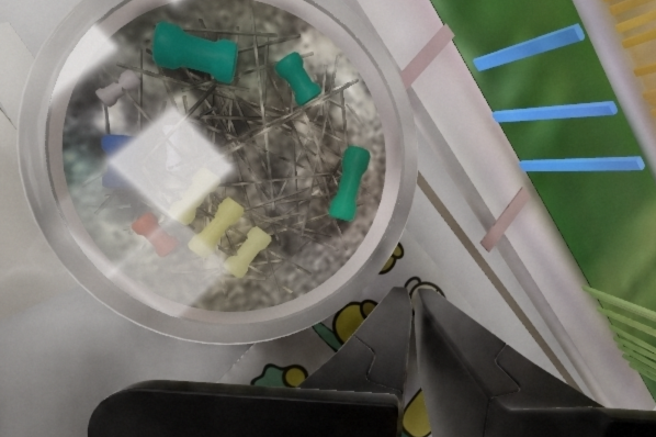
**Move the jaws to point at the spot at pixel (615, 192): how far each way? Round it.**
7 centimeters right, 2 centimeters up

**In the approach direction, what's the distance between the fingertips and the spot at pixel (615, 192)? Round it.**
3 centimeters

